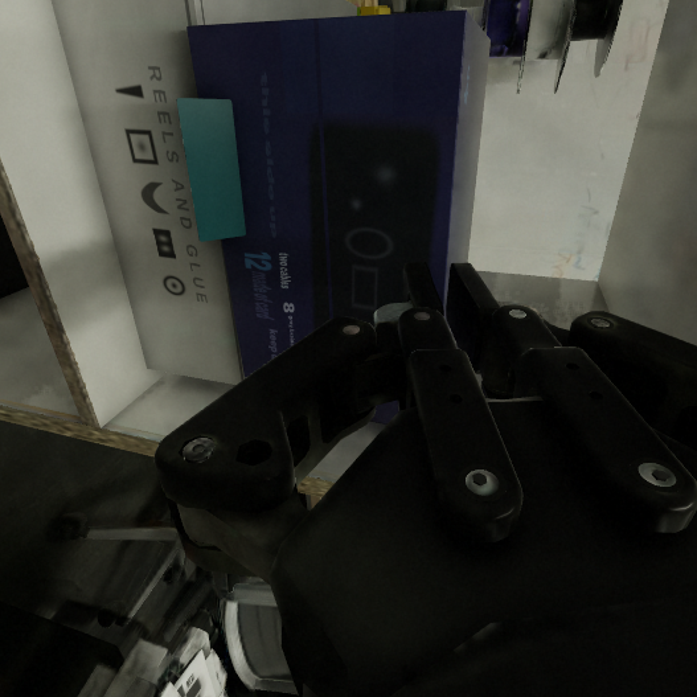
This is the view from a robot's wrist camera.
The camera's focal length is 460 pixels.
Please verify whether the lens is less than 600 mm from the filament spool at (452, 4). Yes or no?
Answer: No.
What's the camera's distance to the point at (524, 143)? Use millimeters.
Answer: Approx. 1069 mm.
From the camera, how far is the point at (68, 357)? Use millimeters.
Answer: Approx. 233 mm.
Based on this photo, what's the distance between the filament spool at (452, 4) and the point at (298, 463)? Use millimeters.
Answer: Approx. 982 mm.
